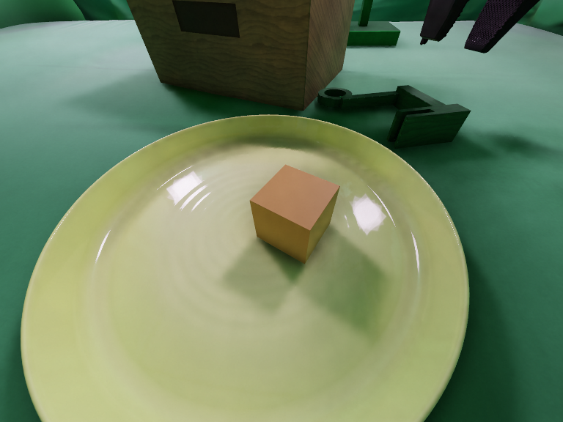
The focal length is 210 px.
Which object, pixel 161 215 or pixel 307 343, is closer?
pixel 307 343

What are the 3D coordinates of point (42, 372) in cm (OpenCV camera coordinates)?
(-7.4, 5.0, 6.4)

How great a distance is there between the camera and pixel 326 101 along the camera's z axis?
0.676ft

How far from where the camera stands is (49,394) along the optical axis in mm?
61

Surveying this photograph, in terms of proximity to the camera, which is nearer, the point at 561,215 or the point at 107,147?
the point at 561,215

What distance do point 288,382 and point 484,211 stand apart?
5.64 inches

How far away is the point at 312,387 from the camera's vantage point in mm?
74

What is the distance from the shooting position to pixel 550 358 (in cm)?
8.1

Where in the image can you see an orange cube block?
[287,197]

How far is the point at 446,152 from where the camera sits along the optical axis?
0.161 metres

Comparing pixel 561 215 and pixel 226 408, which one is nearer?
pixel 226 408

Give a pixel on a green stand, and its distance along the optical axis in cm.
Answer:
(374, 30), 34.5 cm

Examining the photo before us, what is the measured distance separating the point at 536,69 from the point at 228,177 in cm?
43.1

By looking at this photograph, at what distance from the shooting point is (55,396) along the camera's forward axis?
0.201 ft

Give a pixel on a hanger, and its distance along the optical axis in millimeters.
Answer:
(436, 116), 150 millimeters

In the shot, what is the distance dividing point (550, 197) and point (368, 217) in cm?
12.1

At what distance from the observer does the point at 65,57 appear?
347 mm

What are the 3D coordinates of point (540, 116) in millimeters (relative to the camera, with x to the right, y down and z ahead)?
(241, -88, 194)

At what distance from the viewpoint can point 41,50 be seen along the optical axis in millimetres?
373

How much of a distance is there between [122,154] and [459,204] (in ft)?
0.805
